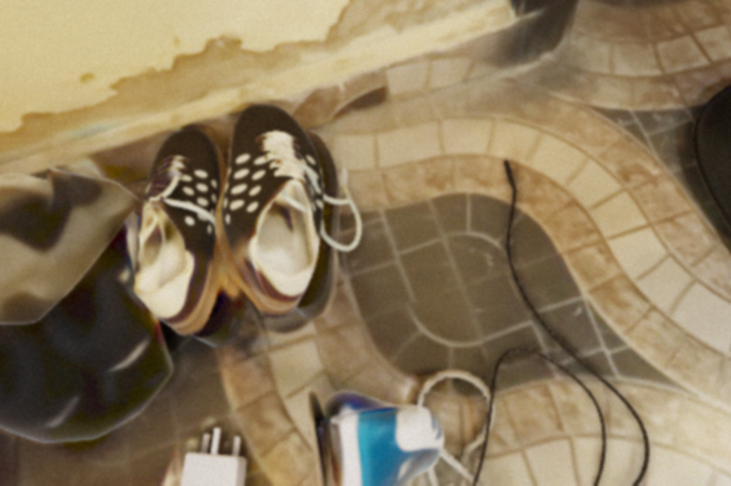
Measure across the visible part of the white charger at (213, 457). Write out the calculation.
Actual span: about 5.7 cm
Edges: (185, 457), (242, 457)
Apparent span = 242 - 185 = 57 px
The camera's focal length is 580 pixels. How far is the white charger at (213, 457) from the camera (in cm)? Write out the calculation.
Distance = focal length * actual span / apparent span = 580 * 5.7 / 57 = 58.0 cm
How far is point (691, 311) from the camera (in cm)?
61.5
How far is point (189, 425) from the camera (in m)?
0.631
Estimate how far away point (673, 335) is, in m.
0.607
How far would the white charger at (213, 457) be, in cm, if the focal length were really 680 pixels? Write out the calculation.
Distance = focal length * actual span / apparent span = 680 * 5.7 / 57 = 68.0 cm
